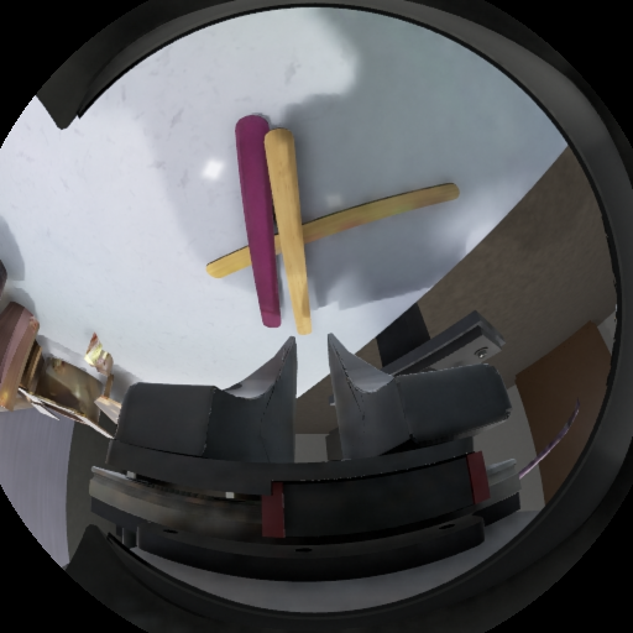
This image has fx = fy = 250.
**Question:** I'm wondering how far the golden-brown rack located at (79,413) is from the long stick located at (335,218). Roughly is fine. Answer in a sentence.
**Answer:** As the crow flies, the long stick located at (335,218) to the golden-brown rack located at (79,413) is 13 inches.

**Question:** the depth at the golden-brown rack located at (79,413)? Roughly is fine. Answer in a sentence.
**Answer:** The golden-brown rack located at (79,413) sits 7 inches from the camera.

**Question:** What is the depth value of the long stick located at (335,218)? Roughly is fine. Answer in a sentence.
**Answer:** The photo places the long stick located at (335,218) at a depth of 4 inches.

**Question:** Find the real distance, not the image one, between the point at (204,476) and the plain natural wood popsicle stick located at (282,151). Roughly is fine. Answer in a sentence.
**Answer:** The segment joining the point at (204,476) and the plain natural wood popsicle stick located at (282,151) has a length of 4 inches.

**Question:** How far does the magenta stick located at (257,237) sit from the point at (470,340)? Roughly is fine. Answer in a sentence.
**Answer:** The direct distance between the point at (470,340) and the magenta stick located at (257,237) works out to 8 inches.

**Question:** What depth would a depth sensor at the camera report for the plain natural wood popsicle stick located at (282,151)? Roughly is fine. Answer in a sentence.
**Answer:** The estimated depth of the plain natural wood popsicle stick located at (282,151) from the camera is 3 inches.

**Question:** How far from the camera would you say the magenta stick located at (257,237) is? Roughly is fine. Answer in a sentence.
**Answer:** Measured from the camera, the magenta stick located at (257,237) is 4 inches away.

